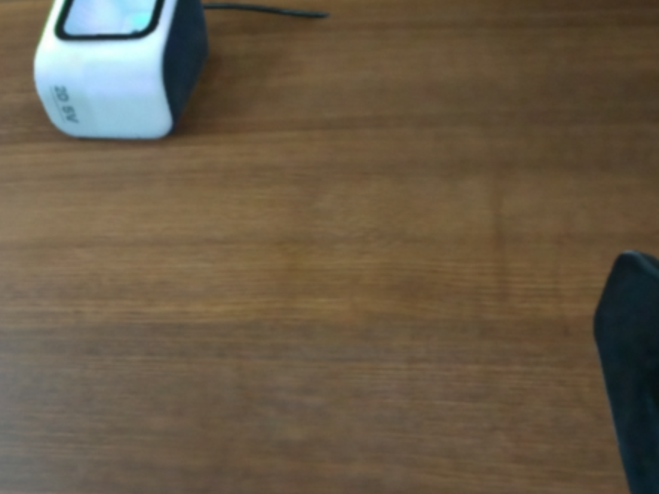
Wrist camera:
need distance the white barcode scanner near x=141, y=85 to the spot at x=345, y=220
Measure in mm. Approximately 157 millimetres.
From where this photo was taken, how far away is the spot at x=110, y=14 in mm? Approximately 436 millimetres.
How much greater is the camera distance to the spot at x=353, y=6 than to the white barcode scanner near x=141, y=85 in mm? Approximately 134 millimetres.
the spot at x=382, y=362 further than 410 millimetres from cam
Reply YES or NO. NO.
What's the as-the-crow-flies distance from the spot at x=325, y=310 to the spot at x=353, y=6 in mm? Approximately 316 millimetres.
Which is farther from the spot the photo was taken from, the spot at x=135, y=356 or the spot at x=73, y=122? The spot at x=73, y=122.
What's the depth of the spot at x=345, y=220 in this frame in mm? Approximately 350 millimetres.
